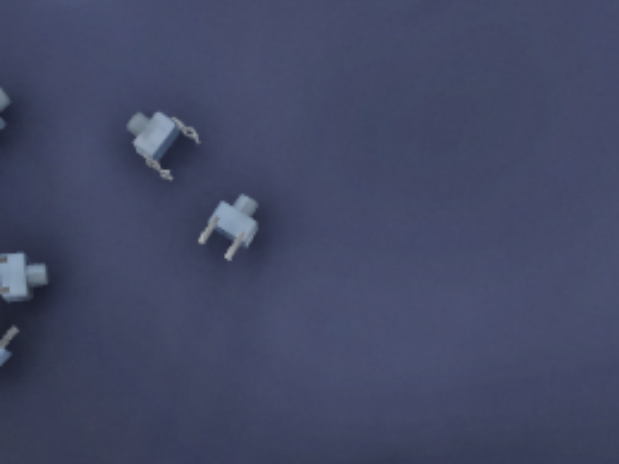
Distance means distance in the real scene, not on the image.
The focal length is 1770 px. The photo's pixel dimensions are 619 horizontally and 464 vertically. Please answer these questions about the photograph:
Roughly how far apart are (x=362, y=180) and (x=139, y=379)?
0.044 metres

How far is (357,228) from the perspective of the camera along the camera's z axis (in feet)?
0.877

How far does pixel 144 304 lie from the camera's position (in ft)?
0.871

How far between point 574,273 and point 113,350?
0.229ft

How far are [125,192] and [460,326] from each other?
0.054 metres

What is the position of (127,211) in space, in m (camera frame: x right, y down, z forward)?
(-0.027, -0.003, 0.268)

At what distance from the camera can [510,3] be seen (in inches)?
10.75

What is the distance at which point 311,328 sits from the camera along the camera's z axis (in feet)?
0.869

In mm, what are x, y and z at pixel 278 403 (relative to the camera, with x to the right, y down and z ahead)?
(-5, 25, 263)

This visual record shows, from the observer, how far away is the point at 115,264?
10.50 inches

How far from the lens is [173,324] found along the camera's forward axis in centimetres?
26.5

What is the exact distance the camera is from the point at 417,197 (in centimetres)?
26.8

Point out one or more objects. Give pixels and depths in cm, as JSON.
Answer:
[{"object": "loose small push switch", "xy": [242, 223], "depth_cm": 26.1}]

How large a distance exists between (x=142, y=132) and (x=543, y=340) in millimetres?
67

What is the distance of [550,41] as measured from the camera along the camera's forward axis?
0.272 m
